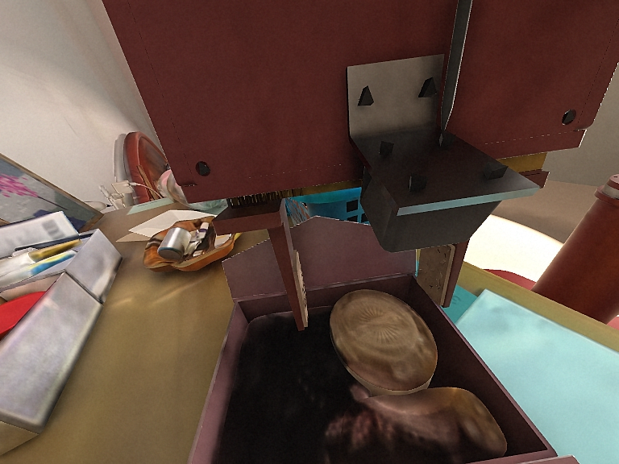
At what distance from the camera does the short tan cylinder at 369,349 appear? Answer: 11.0 cm.
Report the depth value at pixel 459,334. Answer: 10.6 cm.
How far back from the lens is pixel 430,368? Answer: 10.0 cm.
